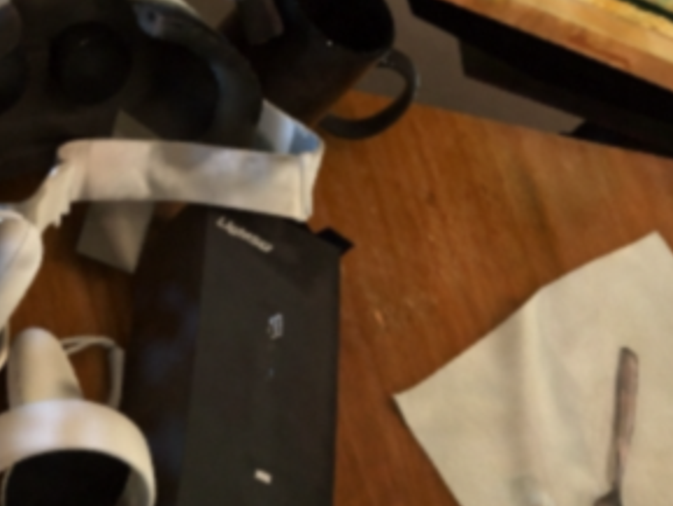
| the white vr headset located at (110,113) to the point at (532,94) dist | 47 cm |
| the point at (529,145) to the point at (404,148) dist | 12 cm |
| the point at (89,346) to the point at (390,322) dist | 22 cm |
